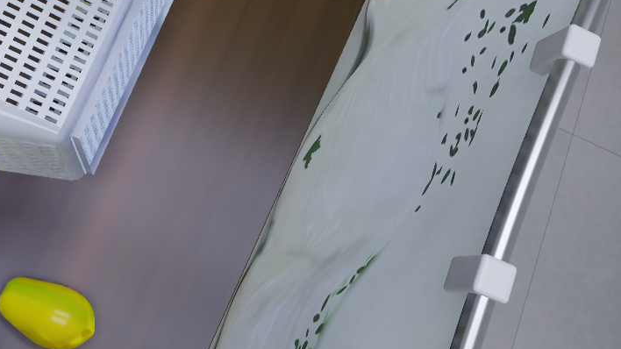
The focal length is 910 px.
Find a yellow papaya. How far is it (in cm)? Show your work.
Pixel: (69, 312)
Edge pixels: (2, 290), (92, 335)
Size in the image = sqrt((92 - 2)**2 + (335 - 290)**2) = 101 px
True size ~ 11.1 cm
Distance from the camera = focal length * true size / size in the image = 910 * 11.1 / 101 = 100.0 cm
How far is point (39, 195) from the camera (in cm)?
109.4
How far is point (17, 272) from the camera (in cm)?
106.8
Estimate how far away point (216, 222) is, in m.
1.142
